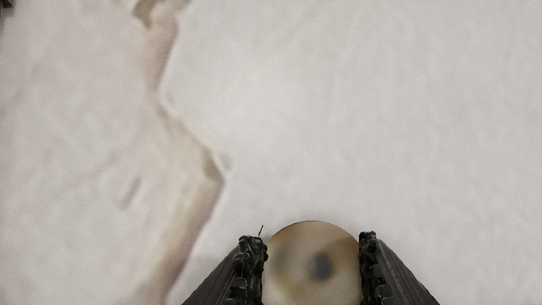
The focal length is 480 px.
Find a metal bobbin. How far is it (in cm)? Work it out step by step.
Pixel: (306, 279)
Endpoints: (261, 279), (361, 279)
Size in pixels = 361 - 261 = 100 px
Actual size ≈ 2.0 cm
Distance = focal length · actual size / size in pixels = 480 · 2.0 / 100 = 9.6 cm
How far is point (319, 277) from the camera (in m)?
0.097
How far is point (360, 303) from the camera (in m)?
0.095
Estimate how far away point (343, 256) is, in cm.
10.0
